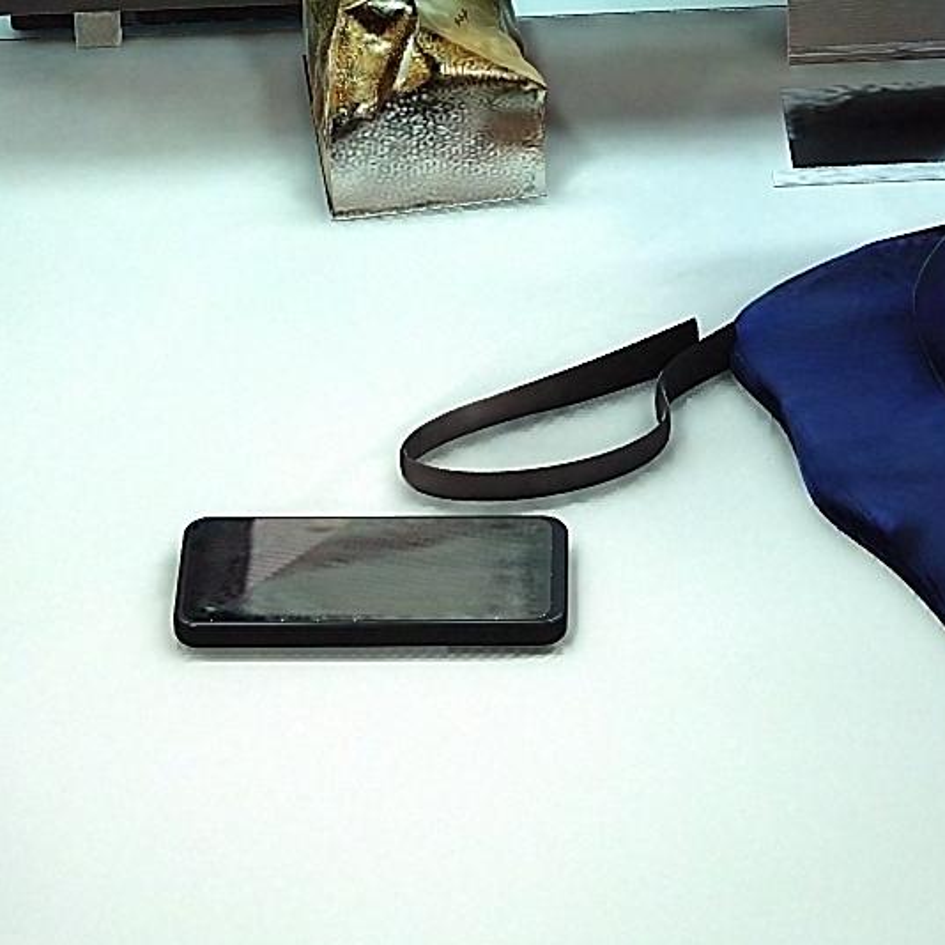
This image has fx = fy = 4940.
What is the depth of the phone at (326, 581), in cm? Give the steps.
True span ~ 16.1 cm
Edge pixels: (177, 581), (567, 581)
Span in the image = 567 - 177 = 390 px
Depth = focal length * true span / span in the image = 4940 * 16.1 / 390 = 203.9 cm
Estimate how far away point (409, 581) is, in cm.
203.7
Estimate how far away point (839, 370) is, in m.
2.137
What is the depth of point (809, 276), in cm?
218.9
